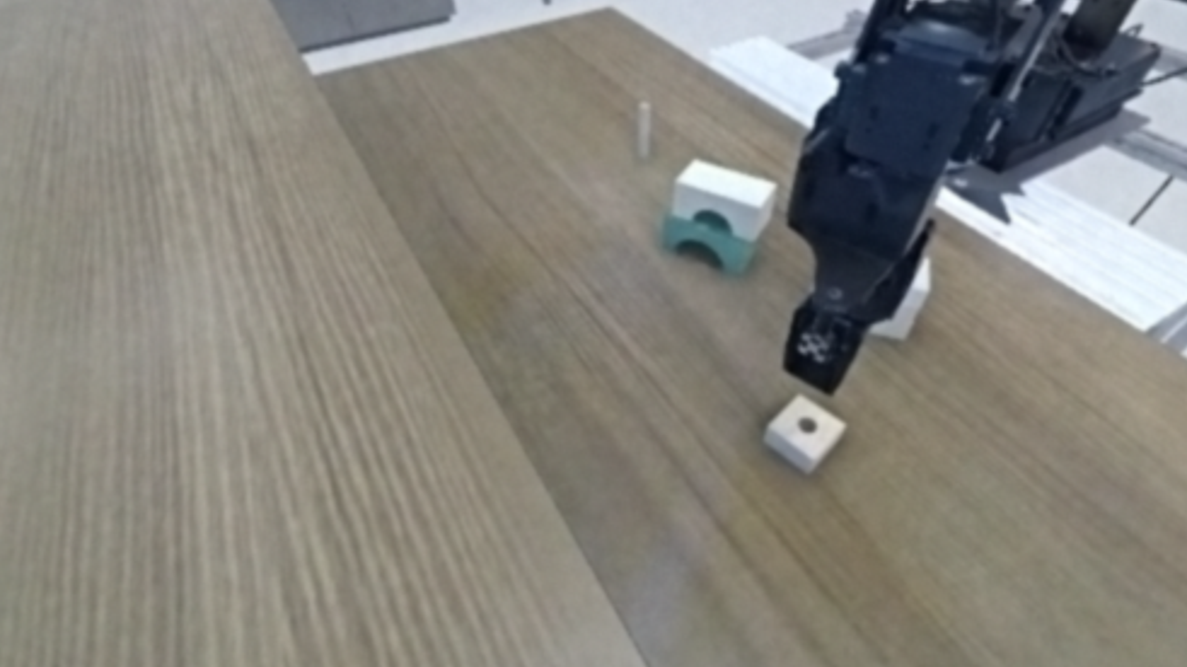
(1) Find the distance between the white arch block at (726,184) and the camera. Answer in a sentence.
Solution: From the viewpoint of this photo, the white arch block at (726,184) is 37.5 centimetres away.
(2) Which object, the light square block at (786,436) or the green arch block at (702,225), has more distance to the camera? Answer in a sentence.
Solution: Of the light square block at (786,436) and the green arch block at (702,225), the one sitting further away is the green arch block.
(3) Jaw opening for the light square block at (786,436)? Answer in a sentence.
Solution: The estimated width of the light square block at (786,436) is 3.1 centimetres.
